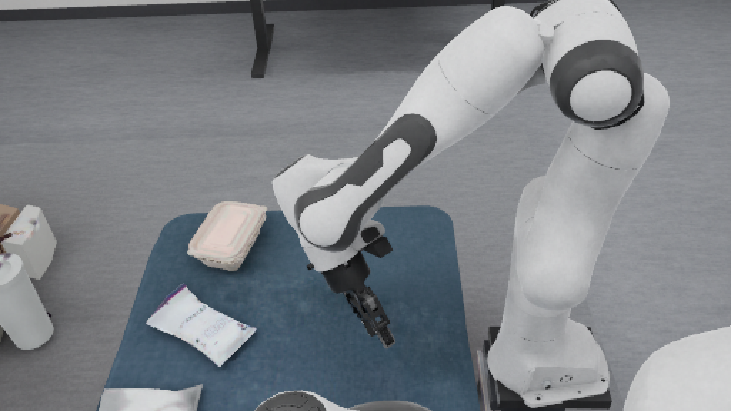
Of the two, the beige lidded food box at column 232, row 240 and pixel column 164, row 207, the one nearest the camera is the beige lidded food box at column 232, row 240.
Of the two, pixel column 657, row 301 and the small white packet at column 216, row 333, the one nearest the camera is the small white packet at column 216, row 333.
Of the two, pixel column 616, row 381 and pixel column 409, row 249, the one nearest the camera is pixel column 409, row 249.
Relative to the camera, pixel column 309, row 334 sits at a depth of 1.33m.
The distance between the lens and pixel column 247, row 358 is 1.28m.
